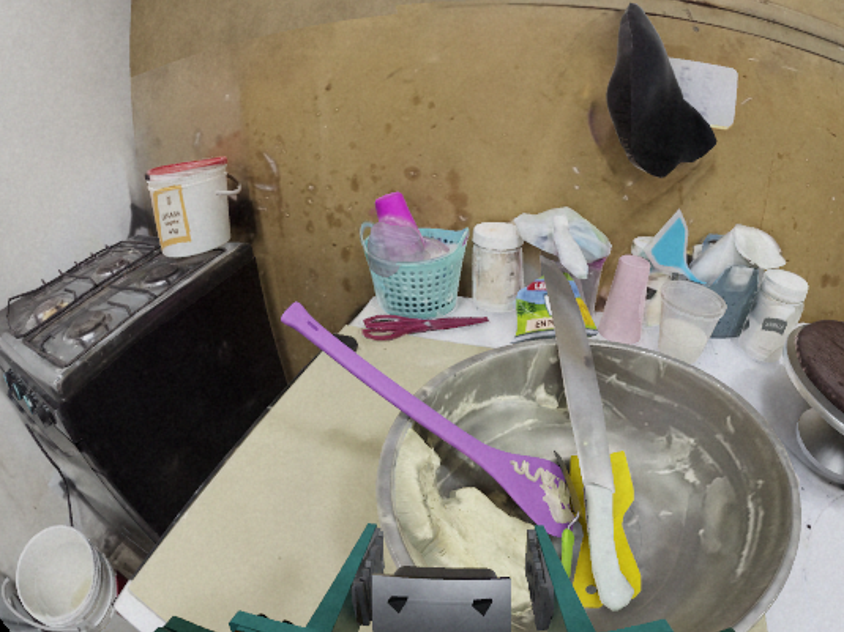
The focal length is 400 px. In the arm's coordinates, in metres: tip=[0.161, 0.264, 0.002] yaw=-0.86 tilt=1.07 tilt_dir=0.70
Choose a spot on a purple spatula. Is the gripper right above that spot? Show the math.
Purple spatula: at (543, 479)
Going straight down, the gripper lands at: (455, 610)
Offset right in the image ≈ 0.083 m
Offset up in the image ≈ 0.154 m
Image right, in the arm's axes = (cos(yaw), sin(yaw)) = (cos(-0.86), sin(-0.86)) = (0.652, -0.758)
Image up, in the arm's axes = (-sin(yaw), cos(yaw)) = (0.758, 0.652)
Move = offset right · image right + offset up · image up = 0.083 · (0.652, -0.758) + 0.154 · (0.758, 0.652) = (0.171, 0.037) m
New position = tip + move = (0.161, 0.264) + (0.171, 0.037) = (0.332, 0.301) m
Distance to move = √(0.171² + 0.037²) = 0.175 m
Lined up (within 0.02 m)? 0.175 ≥ 0.02, so no
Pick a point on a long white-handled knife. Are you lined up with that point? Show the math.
Long white-handled knife: at (603, 553)
Going straight down, the gripper lands at: (455, 610)
Offset right in the image ≈ 0.125 m
Offset up in the image ≈ 0.065 m
Image right, in the arm's axes = (cos(yaw), sin(yaw)) = (cos(-0.86), sin(-0.86)) = (0.652, -0.758)
Image up, in the arm's axes = (-sin(yaw), cos(yaw)) = (0.758, 0.652)
Move = offset right · image right + offset up · image up = 0.125 · (0.652, -0.758) + 0.065 · (0.758, 0.652) = (0.131, -0.052) m
New position = tip + move = (0.161, 0.264) + (0.131, -0.052) = (0.292, 0.212) m
Distance to move = √(0.131² + (-0.052)²) = 0.141 m
Lined up (within 0.02 m)? 0.141 ≥ 0.02, so no
